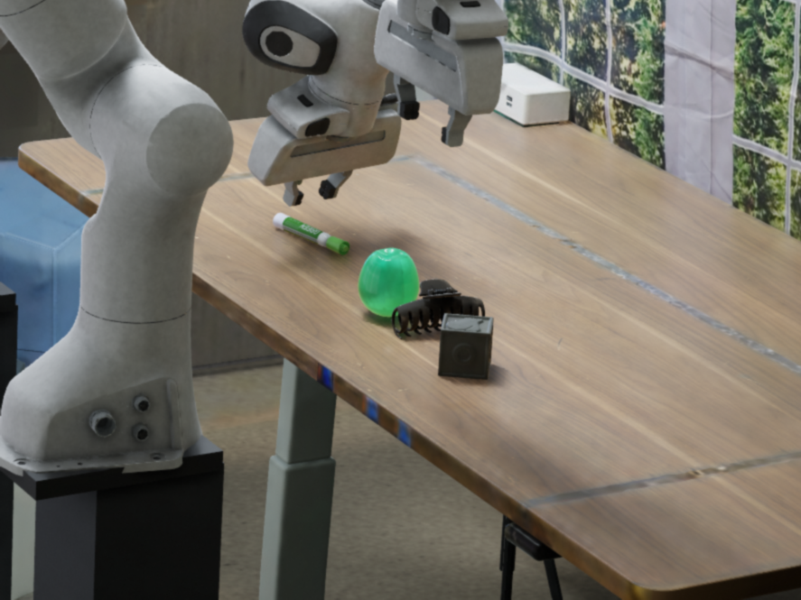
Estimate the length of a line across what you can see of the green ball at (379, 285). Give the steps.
Real size ≈ 7.0 cm
Endpoints: (361, 298), (413, 263)
Apparent size = √((413 − 361)² + (298 − 263)²) = 63 px
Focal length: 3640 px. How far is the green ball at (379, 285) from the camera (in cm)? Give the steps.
Distance = focal length × real size ÷ apparent size = 3640 × 7.0 ÷ 63 = 404.4 cm
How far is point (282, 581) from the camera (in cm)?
495.6
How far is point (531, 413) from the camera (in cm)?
381.0
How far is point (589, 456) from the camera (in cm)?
370.3
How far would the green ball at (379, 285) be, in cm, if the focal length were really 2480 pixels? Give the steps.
Distance = focal length × real size ÷ apparent size = 2480 × 7.0 ÷ 63 = 275.6 cm
